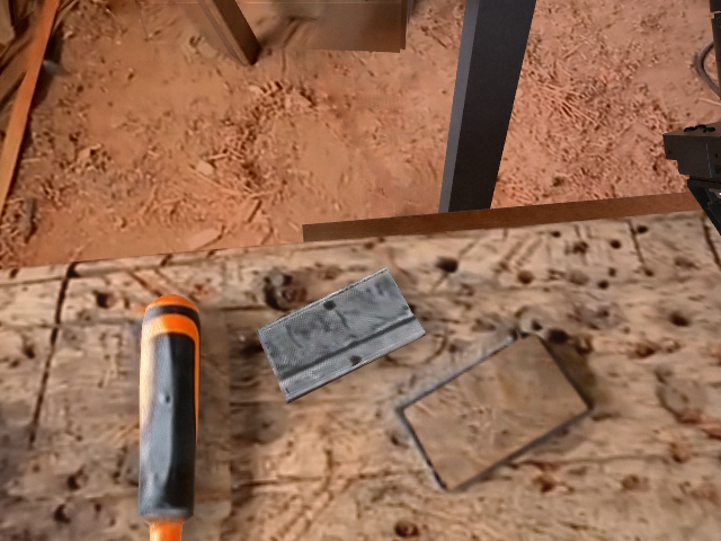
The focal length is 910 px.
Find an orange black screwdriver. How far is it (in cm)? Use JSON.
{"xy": [161, 482], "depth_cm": 43.8}
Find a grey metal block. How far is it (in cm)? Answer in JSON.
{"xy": [336, 349], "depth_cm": 49.4}
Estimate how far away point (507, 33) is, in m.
0.69
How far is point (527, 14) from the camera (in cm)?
67.2
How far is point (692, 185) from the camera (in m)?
0.48
